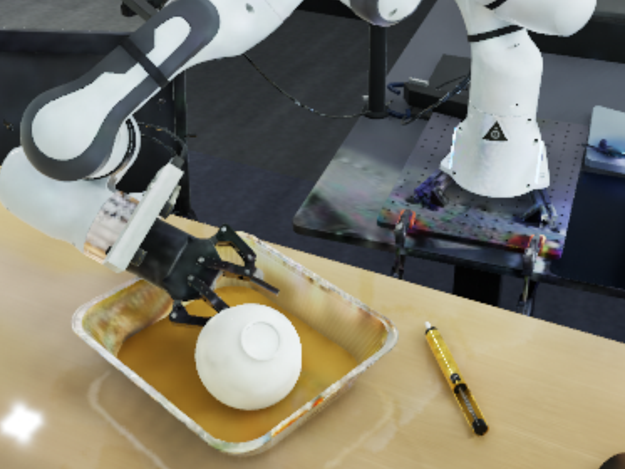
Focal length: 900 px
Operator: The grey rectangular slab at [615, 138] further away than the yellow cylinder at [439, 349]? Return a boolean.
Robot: true
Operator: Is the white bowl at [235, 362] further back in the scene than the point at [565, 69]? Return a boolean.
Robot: false
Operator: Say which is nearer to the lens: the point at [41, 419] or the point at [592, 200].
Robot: the point at [41, 419]
